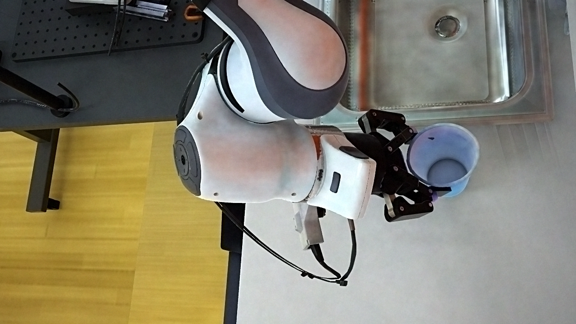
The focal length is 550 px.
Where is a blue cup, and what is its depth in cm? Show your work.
Pixel: (448, 142)
Edges: (414, 135), (471, 173)
Size in the image = √((471 - 414)² + (173 - 135)²) = 69 px
True size ≈ 8.4 cm
Distance = focal length · true size / size in the image = 550 · 8.4 / 69 = 67.0 cm
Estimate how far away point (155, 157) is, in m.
2.03
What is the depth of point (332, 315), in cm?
81.8
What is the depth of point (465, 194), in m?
0.81
